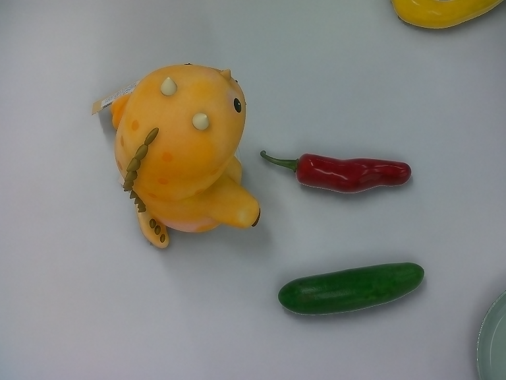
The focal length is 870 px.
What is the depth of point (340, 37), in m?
1.079
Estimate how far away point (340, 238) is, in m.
1.013
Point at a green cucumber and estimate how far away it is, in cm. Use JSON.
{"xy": [394, 282], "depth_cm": 96.2}
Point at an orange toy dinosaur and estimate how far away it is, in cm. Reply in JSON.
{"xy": [168, 182], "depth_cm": 83.5}
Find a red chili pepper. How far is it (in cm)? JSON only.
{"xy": [316, 169], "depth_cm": 98.4}
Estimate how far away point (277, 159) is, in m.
1.007
